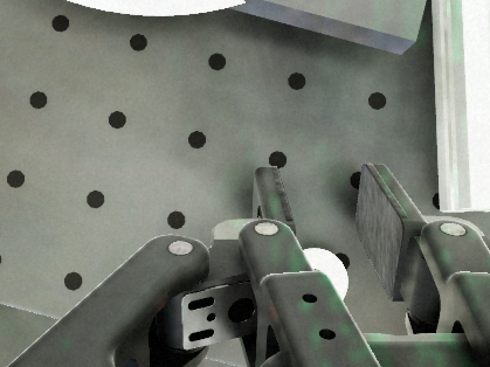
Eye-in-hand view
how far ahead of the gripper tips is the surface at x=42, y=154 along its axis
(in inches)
about 0.5 in

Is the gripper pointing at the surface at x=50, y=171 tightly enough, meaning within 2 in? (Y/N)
N

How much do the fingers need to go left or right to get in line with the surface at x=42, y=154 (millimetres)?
82 mm to the left

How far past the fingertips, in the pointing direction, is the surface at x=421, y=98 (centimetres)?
about 2.1 cm

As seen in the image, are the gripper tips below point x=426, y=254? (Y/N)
N

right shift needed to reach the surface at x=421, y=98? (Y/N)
Y

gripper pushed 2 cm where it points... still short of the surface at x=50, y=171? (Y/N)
N

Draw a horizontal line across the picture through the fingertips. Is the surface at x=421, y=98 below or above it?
above

